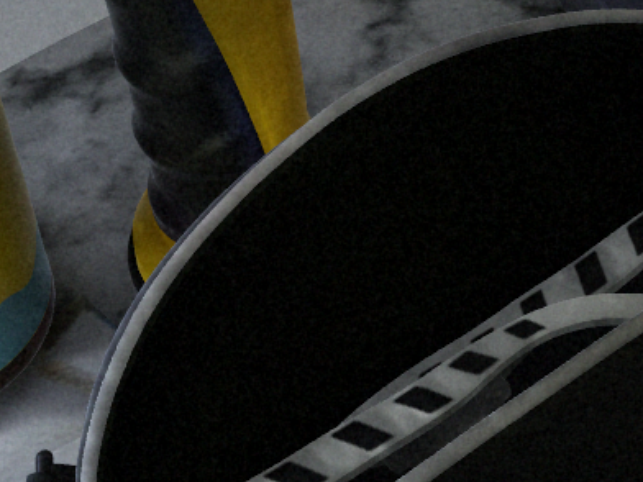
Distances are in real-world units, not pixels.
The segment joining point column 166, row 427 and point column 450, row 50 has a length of 8 centimetres.
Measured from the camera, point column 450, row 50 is 32 centimetres away.
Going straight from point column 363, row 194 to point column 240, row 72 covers 10 centimetres.
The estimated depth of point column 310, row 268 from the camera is 34 centimetres.
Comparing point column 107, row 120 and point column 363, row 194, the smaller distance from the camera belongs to point column 363, row 194.
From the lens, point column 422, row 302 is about 35 centimetres away.
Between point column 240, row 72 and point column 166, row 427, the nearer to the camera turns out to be point column 166, row 427.
